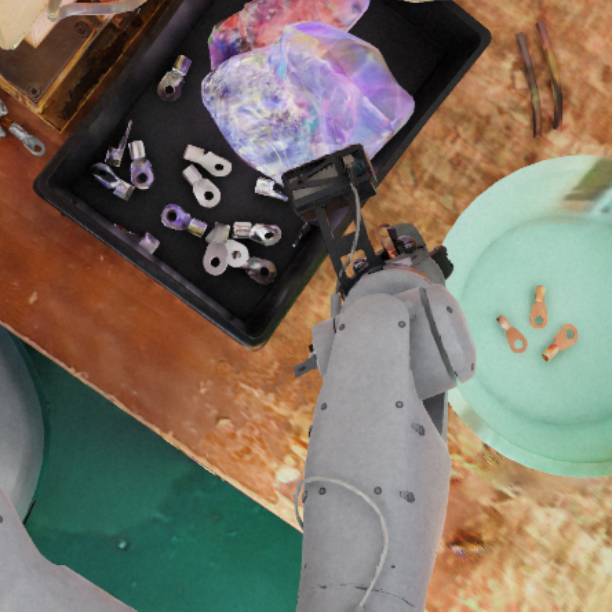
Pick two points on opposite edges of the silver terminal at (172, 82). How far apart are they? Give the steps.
Physical span ≈ 4.4 cm
Opposite edges: (164, 100), (186, 56)
Span in pixels = sqrt((186 - 164)^2 + (100 - 56)^2) = 49 px
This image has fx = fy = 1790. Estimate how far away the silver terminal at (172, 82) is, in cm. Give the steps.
Depth = focal length * physical span / span in pixels = 1790 * 4.4 / 49 = 160.7 cm
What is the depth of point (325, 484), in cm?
116.6
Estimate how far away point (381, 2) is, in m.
1.64
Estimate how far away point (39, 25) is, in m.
1.30
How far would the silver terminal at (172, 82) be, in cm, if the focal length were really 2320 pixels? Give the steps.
Depth = focal length * physical span / span in pixels = 2320 * 4.4 / 49 = 208.3 cm
